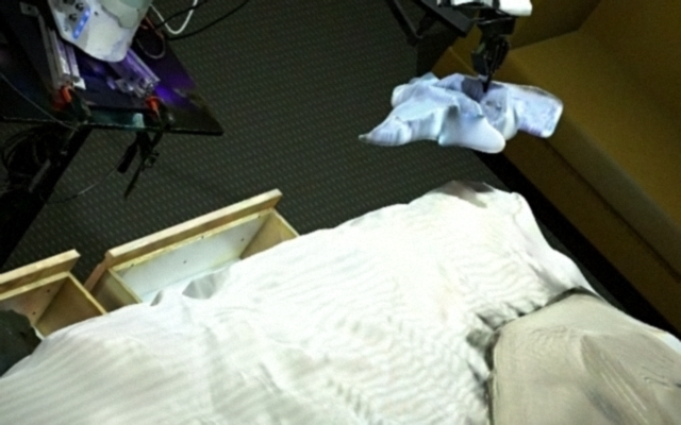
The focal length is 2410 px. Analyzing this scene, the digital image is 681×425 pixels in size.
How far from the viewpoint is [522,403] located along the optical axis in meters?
4.24

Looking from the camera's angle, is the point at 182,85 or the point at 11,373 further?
the point at 182,85

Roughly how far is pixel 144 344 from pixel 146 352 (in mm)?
28

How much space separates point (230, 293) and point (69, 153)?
47.23 inches

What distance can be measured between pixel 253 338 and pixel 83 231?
84.29 inches

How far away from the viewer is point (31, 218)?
17.415 ft

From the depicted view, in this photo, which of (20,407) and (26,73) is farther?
(26,73)

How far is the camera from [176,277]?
5090 millimetres

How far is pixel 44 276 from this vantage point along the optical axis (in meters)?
4.62

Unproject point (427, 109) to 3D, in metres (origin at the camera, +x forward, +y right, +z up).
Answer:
(4.626, 0.167, 0.197)

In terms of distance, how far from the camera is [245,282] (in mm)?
4141

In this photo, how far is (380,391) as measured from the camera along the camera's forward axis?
4.09 metres

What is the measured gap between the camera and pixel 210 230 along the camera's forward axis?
5.05m

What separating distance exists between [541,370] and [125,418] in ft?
3.07

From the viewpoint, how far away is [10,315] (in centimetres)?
444.0

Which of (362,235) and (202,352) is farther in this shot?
(362,235)

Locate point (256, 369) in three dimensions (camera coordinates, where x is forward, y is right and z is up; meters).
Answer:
(3.928, -0.136, -0.256)
